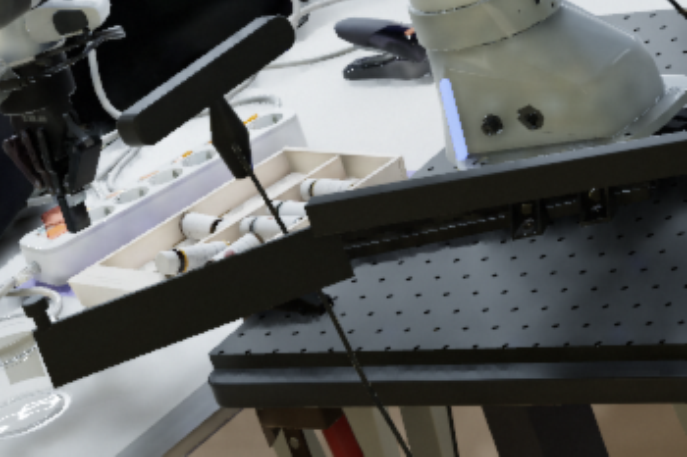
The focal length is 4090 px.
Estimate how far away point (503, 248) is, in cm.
342.9
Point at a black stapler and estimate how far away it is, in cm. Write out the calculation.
Location: (391, 44)
Edges: (382, 20), (382, 78)
Size in pixels = 78 - 20 = 58 px
Actual size ≈ 6.1 cm
Depth = focal length · actual size / size in pixels = 4090 · 6.1 / 58 = 430.2 cm
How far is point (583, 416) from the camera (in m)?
3.698
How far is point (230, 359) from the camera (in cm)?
343.9
